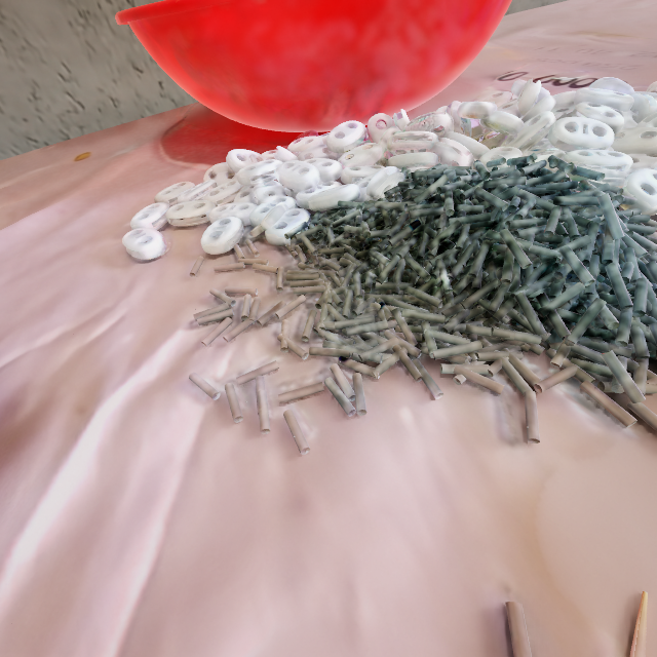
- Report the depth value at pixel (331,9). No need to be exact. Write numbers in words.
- six inches
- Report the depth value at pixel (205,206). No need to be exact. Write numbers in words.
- six inches
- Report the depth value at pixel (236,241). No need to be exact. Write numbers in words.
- six inches
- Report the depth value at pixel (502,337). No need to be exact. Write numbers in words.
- three inches
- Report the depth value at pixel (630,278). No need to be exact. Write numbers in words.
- three inches
